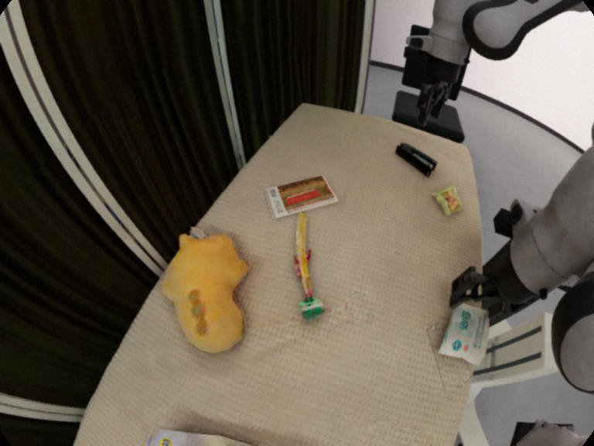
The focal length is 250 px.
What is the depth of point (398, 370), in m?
0.32
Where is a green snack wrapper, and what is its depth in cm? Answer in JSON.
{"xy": [455, 205], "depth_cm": 49.1}
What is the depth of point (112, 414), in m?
0.26
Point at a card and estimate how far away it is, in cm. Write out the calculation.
Position in the image: (295, 200)
Edge pixels: (271, 203), (331, 188)
Size in the image = sqrt((331 - 271)^2 + (203 - 188)^2) = 62 px
Physical size ≈ 13.8 cm
Depth = focal length * physical size / size in the image = 250 * 13.8 / 62 = 55.6 cm
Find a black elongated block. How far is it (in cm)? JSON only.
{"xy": [421, 158], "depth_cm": 58.9}
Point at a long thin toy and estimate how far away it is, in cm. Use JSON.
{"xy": [308, 310], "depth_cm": 35.6}
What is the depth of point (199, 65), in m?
0.64
